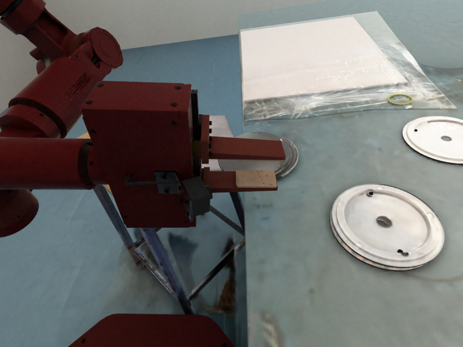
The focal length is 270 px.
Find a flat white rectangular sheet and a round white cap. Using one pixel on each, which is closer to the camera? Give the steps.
Flat white rectangular sheet: pixel (364, 67), depth: about 47.4 cm
Round white cap: pixel (431, 146), depth: about 32.0 cm
Comparison: 32.0 < 47.4
Answer: round white cap
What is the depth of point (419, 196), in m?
0.275
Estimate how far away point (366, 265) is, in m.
0.233
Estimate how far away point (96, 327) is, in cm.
79.0
